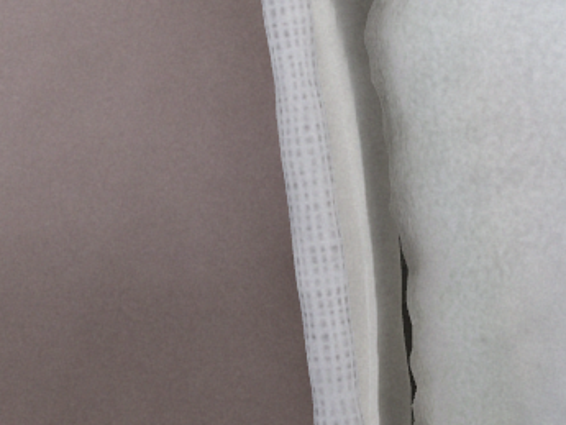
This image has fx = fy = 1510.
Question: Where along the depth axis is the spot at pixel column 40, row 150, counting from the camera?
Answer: roughly 0.330 m

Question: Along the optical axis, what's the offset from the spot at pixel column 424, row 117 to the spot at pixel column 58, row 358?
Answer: roughly 0.082 m

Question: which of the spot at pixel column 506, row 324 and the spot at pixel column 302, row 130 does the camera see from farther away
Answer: the spot at pixel column 506, row 324

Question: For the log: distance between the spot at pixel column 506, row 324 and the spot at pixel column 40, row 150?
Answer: roughly 0.128 m

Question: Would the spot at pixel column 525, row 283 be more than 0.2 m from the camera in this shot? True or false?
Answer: true

